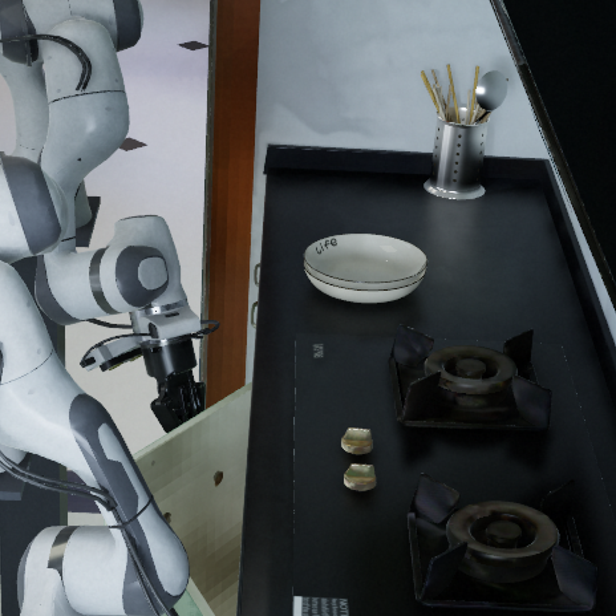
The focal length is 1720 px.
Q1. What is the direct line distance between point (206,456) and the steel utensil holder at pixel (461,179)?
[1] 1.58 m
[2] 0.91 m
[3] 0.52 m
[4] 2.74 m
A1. 2

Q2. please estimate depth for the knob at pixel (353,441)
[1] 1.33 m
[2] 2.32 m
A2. 2

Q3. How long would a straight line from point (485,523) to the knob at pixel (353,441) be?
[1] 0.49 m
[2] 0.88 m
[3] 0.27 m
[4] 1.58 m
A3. 3

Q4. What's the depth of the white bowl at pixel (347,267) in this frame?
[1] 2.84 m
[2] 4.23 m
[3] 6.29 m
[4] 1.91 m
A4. 1

